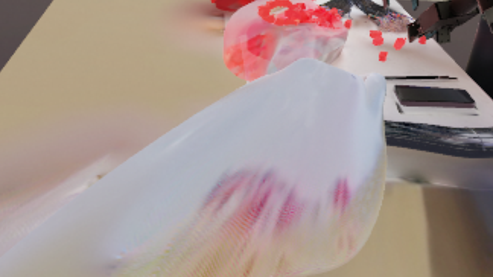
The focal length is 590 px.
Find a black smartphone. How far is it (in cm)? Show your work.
Pixel: (455, 99)
Edge pixels: (395, 95), (473, 98)
Span in the image = √((473 - 395)² + (98 - 95)²) = 78 px
Physical span ≈ 17.2 cm
Depth = focal length · physical span / span in the image = 590 · 17.2 / 78 = 130.1 cm
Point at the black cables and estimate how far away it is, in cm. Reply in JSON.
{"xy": [490, 143], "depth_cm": 109.3}
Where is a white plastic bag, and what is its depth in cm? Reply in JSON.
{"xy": [282, 175], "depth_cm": 88.8}
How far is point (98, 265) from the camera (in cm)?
68.7
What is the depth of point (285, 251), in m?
0.750
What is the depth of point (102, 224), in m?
0.749
